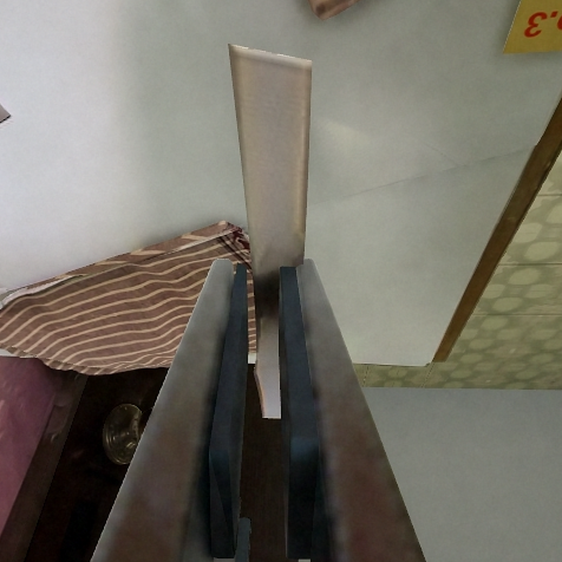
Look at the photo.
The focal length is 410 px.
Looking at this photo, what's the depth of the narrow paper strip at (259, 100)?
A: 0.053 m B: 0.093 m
A
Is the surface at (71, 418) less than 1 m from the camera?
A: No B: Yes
B
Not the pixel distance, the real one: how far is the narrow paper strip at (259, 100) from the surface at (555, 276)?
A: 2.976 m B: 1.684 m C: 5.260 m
B
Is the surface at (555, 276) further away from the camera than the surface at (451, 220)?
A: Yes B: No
A
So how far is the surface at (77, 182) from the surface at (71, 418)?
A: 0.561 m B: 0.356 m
B
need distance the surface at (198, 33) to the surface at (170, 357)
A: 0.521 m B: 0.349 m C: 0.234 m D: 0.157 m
C
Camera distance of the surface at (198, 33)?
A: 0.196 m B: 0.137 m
B
